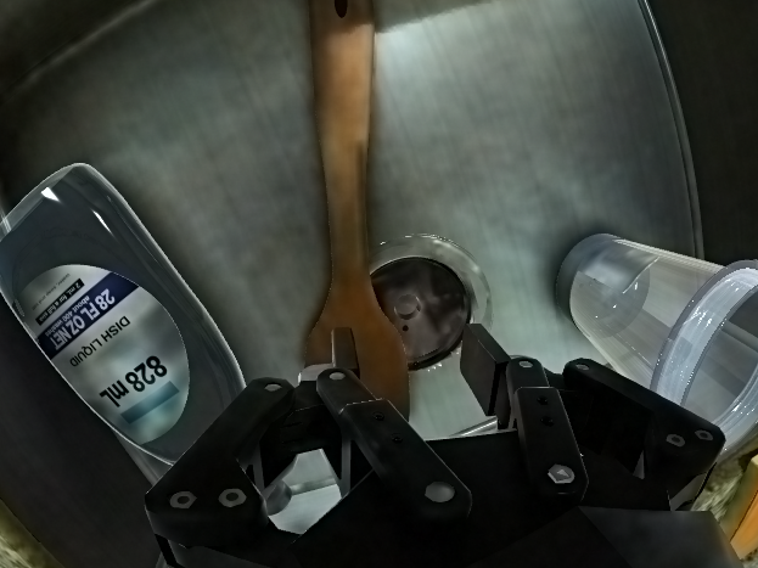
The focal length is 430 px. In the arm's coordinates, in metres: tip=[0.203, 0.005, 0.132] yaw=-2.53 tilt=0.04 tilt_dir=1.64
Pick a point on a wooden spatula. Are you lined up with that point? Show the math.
Wooden spatula: at (332, 40)
Spot straight below the gripper: (376, 265)
Offset right in the picture ≈ -0.028 m
Offset up in the picture ≈ 0.143 m
Picture right, in the arm's axes = (cos(yaw), sin(yaw)) = (cos(-2.53), sin(-2.53)) = (-0.819, -0.574)
Picture up, in the arm's axes = (-sin(yaw), cos(yaw)) = (0.574, -0.819)
Move = offset right · picture right + offset up · picture up = -0.028 · (-0.819, -0.574) + 0.143 · (0.574, -0.819) = (0.105, -0.101) m
Goal = tip + move = (0.203, 0.005) + (0.105, -0.101) = (0.308, -0.096) m
Length of the move = √(0.105² + (-0.101)²) = 0.146 m
Lined up (within 0.02 m)? 0.146 ≥ 0.02, so no
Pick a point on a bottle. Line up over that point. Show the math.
Bottle: at (145, 353)
Spot straight below the gripper: (376, 265)
Offset right in the picture ≈ -0.142 m
Offset up in the picture ≈ -0.036 m
Picture right, in the arm's axes = (cos(yaw), sin(yaw)) = (cos(-2.53), sin(-2.53)) = (-0.819, -0.574)
Picture up, in the arm's axes = (-sin(yaw), cos(yaw)) = (0.574, -0.819)
Move = offset right · picture right + offset up · picture up = -0.142 · (-0.819, -0.574) + (-0.036) · (0.574, -0.819) = (0.096, 0.111) m
Goal = tip + move = (0.203, 0.005) + (0.096, 0.111) = (0.299, 0.116) m
Length of the move = √(0.096² + 0.111²) = 0.147 m
Already lined up (within 0.02 m)? 0.147 ≥ 0.02, so no
